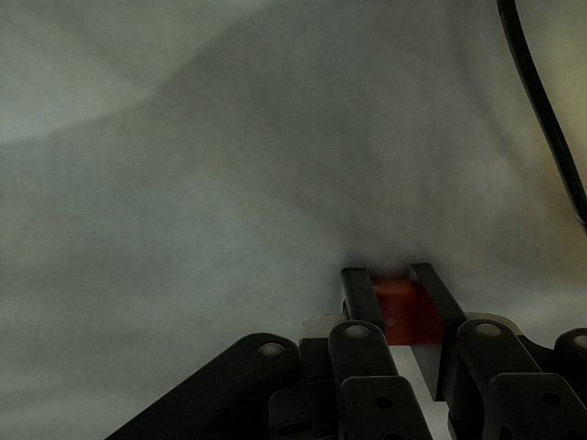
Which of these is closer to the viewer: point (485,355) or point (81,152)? Point (485,355)
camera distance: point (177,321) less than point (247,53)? No
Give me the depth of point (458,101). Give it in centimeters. Around 16.0 centimeters
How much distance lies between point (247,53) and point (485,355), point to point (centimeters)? Around 8.9 centimeters
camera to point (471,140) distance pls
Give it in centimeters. Around 16.3 centimeters
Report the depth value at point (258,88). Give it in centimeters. Around 14.8 centimeters
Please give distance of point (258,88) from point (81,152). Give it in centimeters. Around 4.9 centimeters
